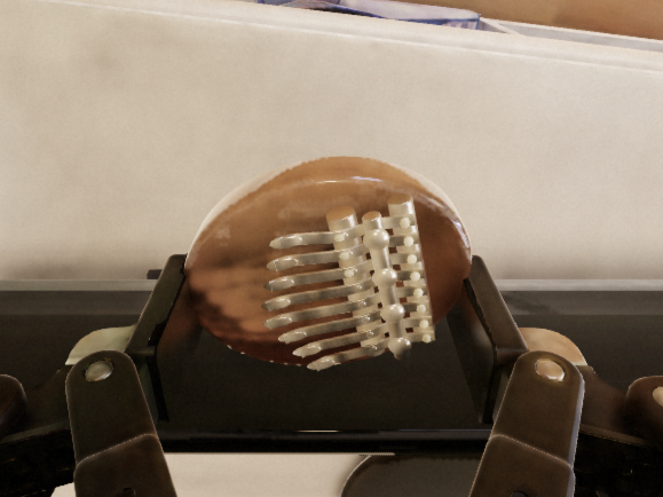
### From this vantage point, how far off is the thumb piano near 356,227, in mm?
I'd estimate 105 millimeters.

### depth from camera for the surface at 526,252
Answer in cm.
Looks like 26 centimeters.

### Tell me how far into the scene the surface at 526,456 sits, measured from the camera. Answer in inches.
About 3 inches from the camera.

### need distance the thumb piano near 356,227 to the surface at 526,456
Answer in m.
Straight line: 0.05 meters.

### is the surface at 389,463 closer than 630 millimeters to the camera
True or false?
True

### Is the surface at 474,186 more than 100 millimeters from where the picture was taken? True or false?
True

